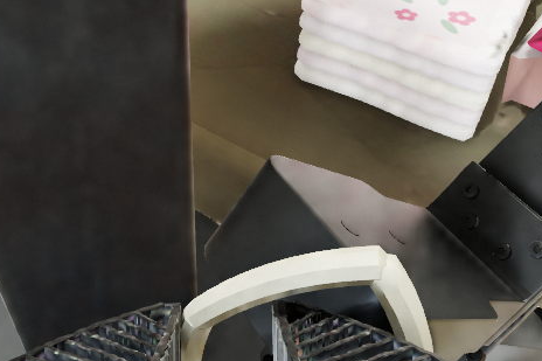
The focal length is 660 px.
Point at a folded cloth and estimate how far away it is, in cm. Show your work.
Pixel: (389, 84)
Opposite edges: (296, 56), (479, 119)
Span in pixels = √((479 - 296)² + (119 - 56)²) = 194 px
Real span ≈ 25.1 cm
Distance from the camera = focal length × real span / span in pixels = 660 × 25.1 / 194 = 85.4 cm
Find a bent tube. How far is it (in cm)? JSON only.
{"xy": [247, 290], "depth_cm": 10.8}
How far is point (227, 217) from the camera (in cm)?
14.3
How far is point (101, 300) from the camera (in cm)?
50.0
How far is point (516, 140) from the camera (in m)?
0.183
